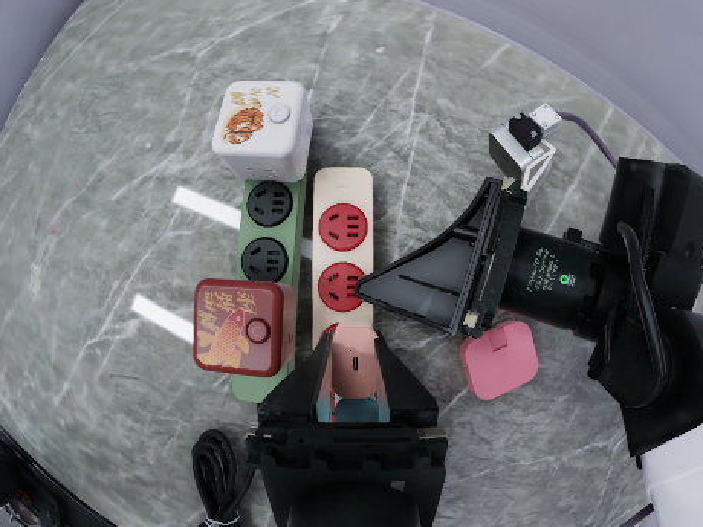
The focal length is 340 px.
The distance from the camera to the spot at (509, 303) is 192 mm.
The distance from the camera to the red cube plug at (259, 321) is 188 mm.
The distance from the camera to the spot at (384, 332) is 280 mm.
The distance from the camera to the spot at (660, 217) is 129 mm.
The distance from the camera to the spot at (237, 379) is 247 mm.
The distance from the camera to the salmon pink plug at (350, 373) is 191 mm.
